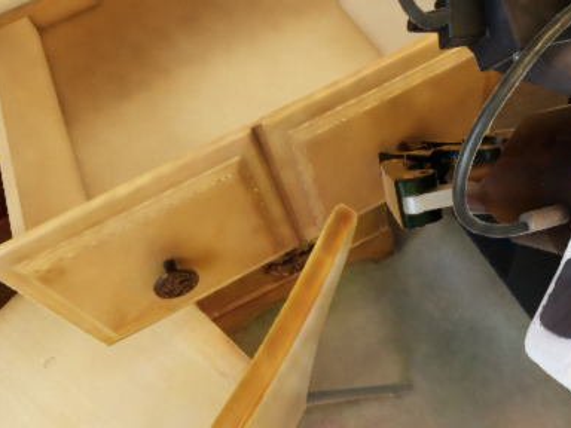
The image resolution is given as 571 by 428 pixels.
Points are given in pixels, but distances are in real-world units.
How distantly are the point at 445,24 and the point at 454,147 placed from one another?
13.6 centimetres

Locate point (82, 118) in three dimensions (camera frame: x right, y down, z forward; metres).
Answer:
(-0.205, -0.097, 0.541)

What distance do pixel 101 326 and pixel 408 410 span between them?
67.6 centimetres

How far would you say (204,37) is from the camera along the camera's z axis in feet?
1.858

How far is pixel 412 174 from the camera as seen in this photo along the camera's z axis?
272 millimetres

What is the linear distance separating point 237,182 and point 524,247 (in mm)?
604

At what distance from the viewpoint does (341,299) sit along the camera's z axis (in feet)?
3.411

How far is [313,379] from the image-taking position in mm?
971

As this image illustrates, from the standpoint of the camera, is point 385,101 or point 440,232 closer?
point 385,101

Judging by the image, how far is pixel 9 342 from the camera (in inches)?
24.94

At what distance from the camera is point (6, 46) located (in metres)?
0.483

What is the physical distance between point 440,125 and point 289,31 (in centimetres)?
23.4

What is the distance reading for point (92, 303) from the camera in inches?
14.27

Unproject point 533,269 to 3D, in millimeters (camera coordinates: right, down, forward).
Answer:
(380, 86, 792)

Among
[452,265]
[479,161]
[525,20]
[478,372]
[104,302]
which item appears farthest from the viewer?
[452,265]

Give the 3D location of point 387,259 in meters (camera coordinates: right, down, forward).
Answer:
(0.208, 0.093, 1.063)

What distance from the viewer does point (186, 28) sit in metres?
0.580

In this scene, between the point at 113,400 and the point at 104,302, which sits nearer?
the point at 104,302

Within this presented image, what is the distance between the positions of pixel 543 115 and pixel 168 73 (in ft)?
1.330

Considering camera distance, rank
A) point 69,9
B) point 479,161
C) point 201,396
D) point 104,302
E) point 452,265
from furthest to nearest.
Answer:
point 452,265, point 69,9, point 201,396, point 104,302, point 479,161

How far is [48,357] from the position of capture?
2.033ft

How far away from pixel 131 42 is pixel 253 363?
517 mm

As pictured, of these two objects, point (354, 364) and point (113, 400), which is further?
point (354, 364)
